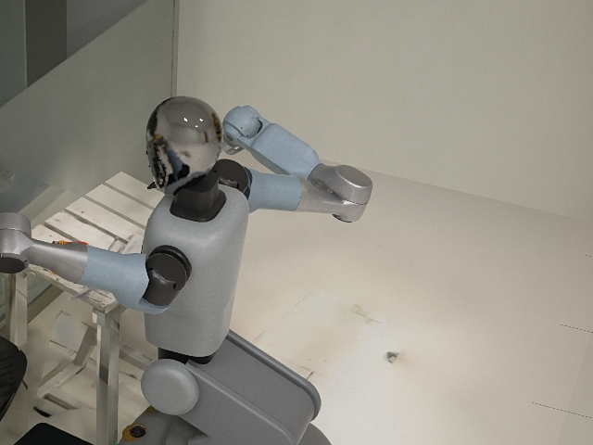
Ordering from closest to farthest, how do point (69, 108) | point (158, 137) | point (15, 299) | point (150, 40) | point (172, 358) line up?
point (158, 137), point (172, 358), point (15, 299), point (69, 108), point (150, 40)

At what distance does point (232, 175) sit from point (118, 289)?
0.496 metres

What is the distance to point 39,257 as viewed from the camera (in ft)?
12.079

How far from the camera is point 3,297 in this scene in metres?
5.000

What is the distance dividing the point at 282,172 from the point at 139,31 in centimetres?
105.6

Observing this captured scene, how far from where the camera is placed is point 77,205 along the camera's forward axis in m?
4.642

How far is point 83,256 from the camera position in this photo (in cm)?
372.7

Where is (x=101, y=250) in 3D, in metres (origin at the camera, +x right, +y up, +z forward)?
(-0.422, -0.061, 3.766)

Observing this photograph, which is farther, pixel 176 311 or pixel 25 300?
pixel 25 300

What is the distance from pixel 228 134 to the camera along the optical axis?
4.455 metres

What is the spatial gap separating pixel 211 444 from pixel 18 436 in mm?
786

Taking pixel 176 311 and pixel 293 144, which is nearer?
pixel 176 311

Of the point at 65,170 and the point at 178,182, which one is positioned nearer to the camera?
the point at 178,182

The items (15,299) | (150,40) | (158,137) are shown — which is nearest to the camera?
(158,137)

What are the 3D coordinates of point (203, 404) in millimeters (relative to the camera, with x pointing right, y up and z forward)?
(-222, -433, 4144)

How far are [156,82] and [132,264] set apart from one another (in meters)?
1.749

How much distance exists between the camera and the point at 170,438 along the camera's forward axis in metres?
4.294

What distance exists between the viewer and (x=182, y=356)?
414.2 centimetres

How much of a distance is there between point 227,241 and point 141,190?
86.7cm

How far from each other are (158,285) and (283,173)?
27.86 inches

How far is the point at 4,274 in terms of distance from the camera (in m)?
4.445

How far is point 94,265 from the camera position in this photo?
3.736 metres

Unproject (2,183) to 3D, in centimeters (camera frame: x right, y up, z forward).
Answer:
(-81.0, 10.8, 479.4)
